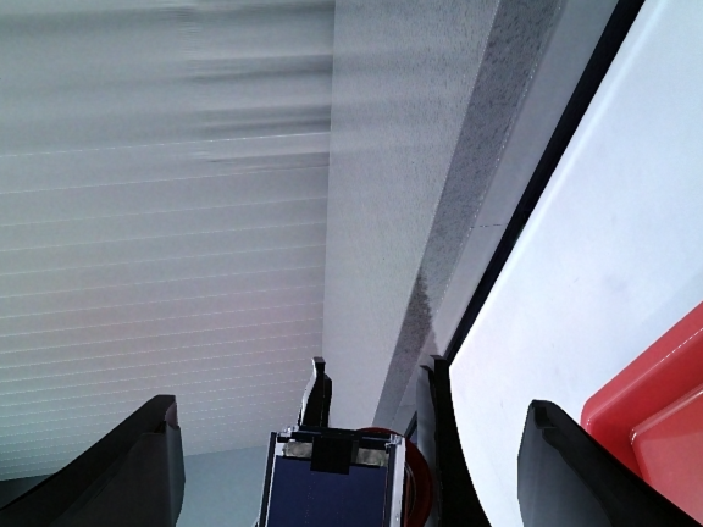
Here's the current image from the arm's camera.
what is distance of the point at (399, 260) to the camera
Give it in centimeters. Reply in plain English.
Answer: Relative to the camera, the point at (399, 260) sits at a depth of 74.2cm.
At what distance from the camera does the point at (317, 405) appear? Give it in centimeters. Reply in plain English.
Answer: The depth of the point at (317, 405) is 19.3cm.
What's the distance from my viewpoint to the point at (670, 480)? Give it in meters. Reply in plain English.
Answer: The depth of the point at (670, 480) is 0.407m.
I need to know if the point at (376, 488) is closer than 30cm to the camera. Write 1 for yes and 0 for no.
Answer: 1
